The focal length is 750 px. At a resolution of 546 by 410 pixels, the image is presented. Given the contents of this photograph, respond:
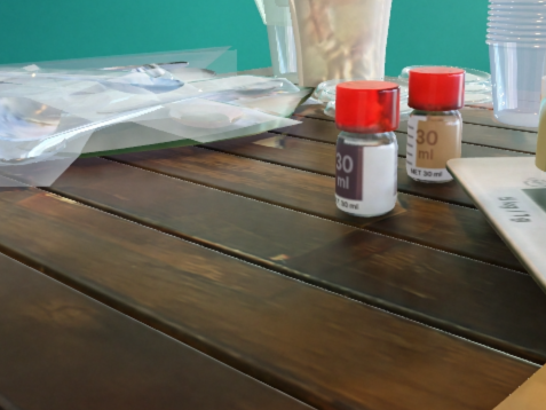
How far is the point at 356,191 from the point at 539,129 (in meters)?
0.074

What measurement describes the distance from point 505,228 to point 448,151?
0.111 m

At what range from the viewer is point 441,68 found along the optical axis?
0.346m

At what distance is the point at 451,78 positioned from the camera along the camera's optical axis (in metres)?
0.329

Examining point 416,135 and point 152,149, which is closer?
point 416,135

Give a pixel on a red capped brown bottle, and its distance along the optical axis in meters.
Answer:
[444, 131], 0.336 meters

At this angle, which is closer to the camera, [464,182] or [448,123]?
[464,182]

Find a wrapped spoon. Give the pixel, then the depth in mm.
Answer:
(210, 92), 470 mm

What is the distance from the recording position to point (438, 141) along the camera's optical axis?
33.7 cm

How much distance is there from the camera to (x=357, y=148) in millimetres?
292

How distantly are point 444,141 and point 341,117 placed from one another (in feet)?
0.225

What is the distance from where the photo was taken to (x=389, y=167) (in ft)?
0.970

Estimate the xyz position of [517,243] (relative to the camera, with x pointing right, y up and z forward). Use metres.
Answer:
(0.073, -0.011, 0.221)

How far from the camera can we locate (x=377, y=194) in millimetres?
296

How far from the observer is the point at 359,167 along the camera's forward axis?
0.293 meters

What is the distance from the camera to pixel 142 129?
427 millimetres

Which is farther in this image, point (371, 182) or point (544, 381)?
point (371, 182)

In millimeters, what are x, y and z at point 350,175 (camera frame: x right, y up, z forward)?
(31, 12, 296)

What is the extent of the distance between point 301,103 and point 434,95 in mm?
194
